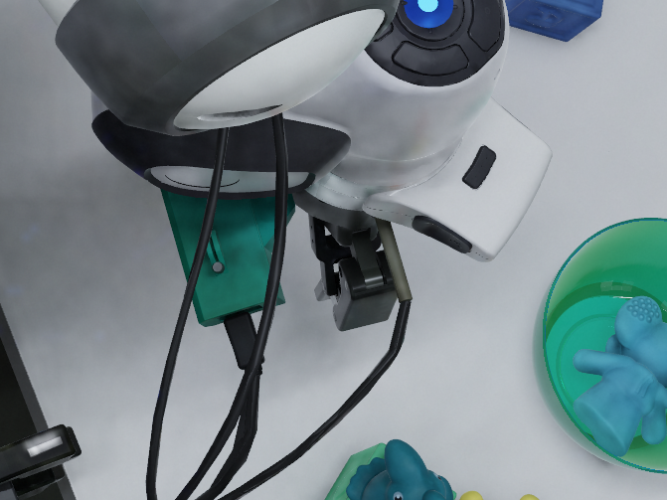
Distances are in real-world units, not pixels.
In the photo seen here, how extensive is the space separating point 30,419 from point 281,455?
2.116ft

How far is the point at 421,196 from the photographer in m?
1.23

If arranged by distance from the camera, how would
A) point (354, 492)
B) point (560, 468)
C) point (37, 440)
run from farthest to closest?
point (560, 468), point (354, 492), point (37, 440)

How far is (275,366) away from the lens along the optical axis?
1.56 meters

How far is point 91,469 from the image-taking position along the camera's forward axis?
4.954 ft

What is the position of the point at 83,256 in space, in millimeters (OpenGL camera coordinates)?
(-143, -4, -1536)

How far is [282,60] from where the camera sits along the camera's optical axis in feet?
2.40

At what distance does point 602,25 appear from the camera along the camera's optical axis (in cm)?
167.3

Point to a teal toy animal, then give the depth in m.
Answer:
(384, 495), 1.460 m

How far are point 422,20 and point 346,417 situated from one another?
0.51 m

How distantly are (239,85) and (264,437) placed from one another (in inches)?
32.55

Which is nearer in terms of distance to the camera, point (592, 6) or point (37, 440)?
point (37, 440)

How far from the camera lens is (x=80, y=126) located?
155.3 cm

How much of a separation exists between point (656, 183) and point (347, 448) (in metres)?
0.27

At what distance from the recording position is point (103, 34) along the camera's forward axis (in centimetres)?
72.8

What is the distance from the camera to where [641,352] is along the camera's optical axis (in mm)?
1594

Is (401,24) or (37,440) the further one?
(37,440)

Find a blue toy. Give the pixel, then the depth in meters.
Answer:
[653, 347], 1.593 meters

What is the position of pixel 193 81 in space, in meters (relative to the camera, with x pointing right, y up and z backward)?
(-0.038, 0.046, -0.726)
